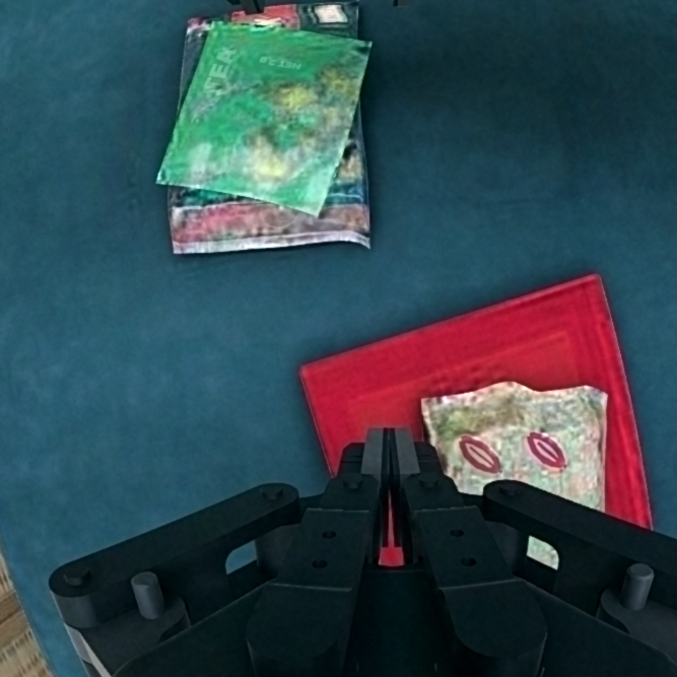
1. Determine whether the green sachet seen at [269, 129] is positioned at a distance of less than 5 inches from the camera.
Nope
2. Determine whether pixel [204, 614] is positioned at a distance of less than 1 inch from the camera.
Nope
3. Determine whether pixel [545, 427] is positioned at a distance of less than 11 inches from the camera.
Yep
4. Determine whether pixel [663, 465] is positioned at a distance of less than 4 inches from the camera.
Nope
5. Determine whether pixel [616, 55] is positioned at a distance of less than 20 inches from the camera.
Yep
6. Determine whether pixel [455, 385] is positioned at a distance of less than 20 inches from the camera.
Yep
